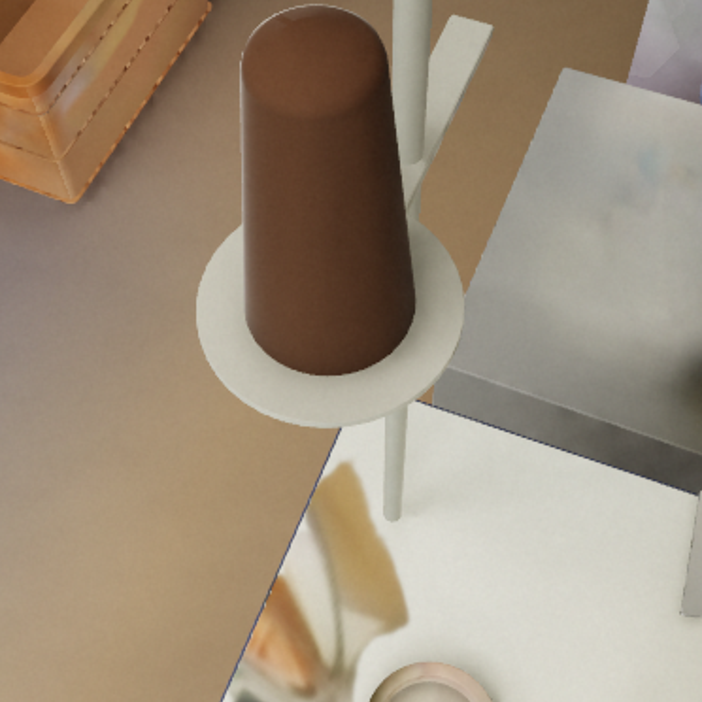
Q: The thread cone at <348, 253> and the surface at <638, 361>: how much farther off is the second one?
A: 711 mm
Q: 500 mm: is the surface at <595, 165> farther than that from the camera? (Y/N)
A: Y
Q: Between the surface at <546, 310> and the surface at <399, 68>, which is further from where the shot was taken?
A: the surface at <546, 310>
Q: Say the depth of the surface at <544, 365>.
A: 1049 mm
